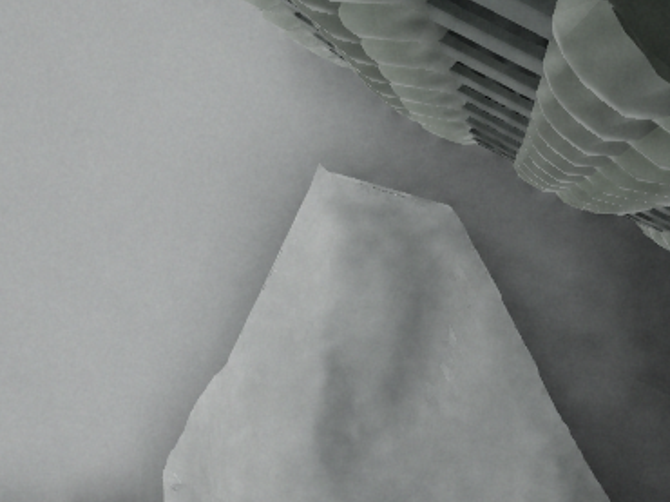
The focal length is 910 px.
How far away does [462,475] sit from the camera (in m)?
0.07

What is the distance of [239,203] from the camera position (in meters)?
0.10

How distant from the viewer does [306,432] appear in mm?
68

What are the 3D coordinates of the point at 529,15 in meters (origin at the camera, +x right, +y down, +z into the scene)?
(0.004, -0.005, 0.020)

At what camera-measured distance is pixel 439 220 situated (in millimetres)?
72

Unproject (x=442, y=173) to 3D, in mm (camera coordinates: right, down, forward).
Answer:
(12, -9, 99)

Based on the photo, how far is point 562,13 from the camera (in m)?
0.02

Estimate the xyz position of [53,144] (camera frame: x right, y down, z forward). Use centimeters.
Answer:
(-3.1, -1.2, 10.4)

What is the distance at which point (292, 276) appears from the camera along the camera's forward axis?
75 mm

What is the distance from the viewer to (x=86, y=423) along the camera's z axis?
10.2 centimetres

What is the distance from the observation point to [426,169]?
3.90 inches

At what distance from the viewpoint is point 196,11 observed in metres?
0.10

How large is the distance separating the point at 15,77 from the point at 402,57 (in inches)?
3.19
